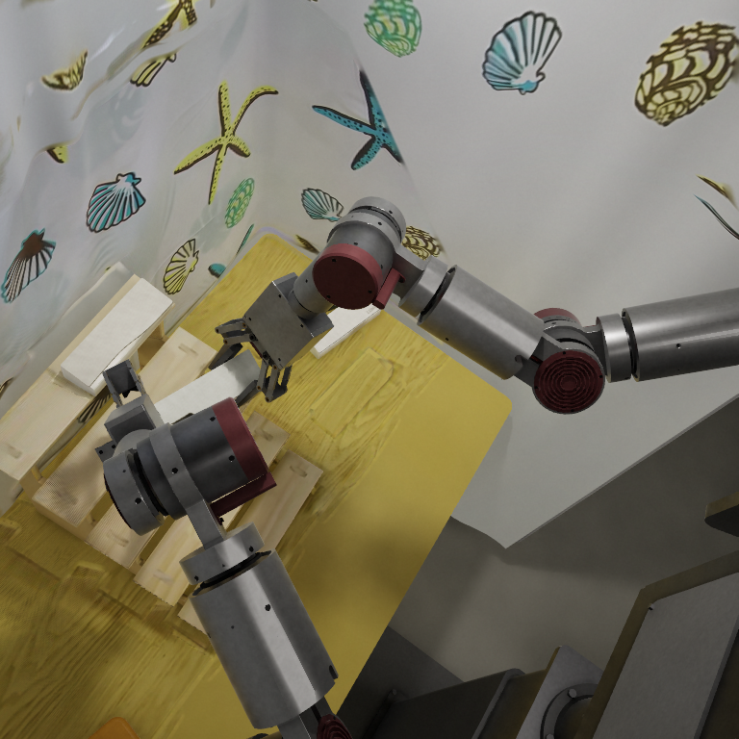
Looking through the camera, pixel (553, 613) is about 2.0 meters away.
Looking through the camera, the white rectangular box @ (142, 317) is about 1.0 meters away.
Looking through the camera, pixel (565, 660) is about 1.0 meters away.
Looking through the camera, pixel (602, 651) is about 2.0 meters away.
